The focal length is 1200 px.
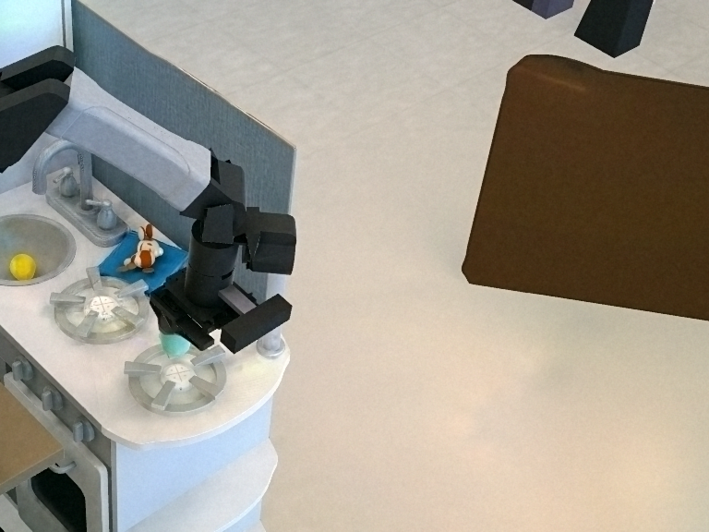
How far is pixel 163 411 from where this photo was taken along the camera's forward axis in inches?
62.10

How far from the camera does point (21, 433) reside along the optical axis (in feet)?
4.640

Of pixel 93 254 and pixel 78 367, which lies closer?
pixel 78 367

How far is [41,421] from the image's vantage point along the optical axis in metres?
1.706

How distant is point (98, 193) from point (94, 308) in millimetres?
278

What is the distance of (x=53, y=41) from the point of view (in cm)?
178.8

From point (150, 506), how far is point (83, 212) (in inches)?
17.96

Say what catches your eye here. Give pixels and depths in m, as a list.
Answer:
- spout (37, 175): 1.726 m
- toy sink bowl (49, 252): 1.850 m

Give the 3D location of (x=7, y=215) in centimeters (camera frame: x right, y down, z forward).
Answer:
(-52.9, -7.7, 184.2)

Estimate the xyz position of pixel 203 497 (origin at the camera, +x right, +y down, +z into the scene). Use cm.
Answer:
(-22.3, 34.2, 177.8)

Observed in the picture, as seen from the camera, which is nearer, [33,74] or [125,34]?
[33,74]

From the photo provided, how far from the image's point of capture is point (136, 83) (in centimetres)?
173.9

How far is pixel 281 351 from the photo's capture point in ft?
5.539

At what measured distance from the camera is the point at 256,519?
6.574 ft

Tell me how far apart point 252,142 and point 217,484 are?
1.761ft

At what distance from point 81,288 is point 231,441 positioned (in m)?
0.317

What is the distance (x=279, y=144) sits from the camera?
1548 millimetres

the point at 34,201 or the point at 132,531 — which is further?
the point at 34,201
